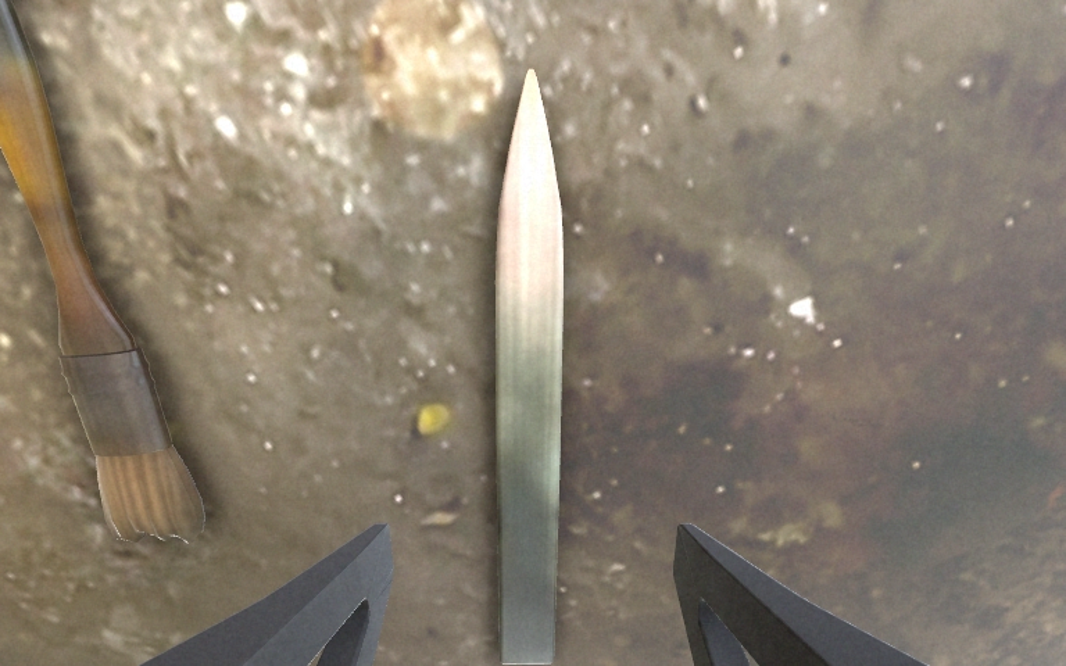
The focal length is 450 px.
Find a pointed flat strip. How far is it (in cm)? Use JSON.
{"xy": [525, 183], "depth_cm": 13.4}
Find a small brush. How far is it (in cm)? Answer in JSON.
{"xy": [156, 477], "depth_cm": 15.2}
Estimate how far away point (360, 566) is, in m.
0.082
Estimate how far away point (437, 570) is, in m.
0.179
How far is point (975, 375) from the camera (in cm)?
16.0
